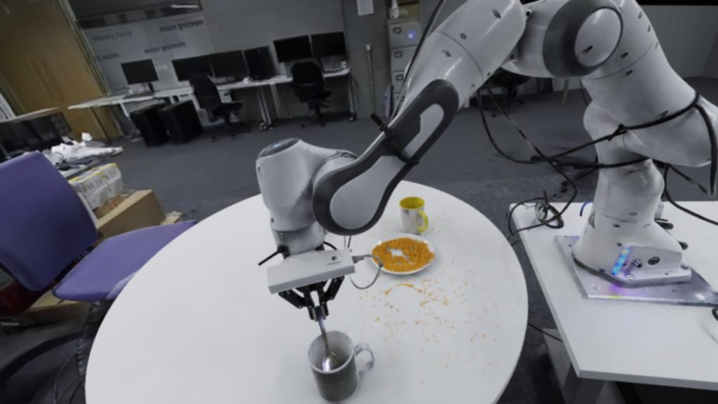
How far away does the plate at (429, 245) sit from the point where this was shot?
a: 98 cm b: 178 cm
a
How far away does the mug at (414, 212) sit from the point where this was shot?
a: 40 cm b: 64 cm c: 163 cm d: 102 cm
d
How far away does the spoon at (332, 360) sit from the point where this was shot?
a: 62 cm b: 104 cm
a
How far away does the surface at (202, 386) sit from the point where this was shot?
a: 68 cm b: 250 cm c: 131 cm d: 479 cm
a
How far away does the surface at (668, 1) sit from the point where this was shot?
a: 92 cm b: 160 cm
a
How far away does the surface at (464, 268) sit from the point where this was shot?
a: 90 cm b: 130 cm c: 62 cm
a
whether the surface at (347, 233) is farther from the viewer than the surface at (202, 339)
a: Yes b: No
b
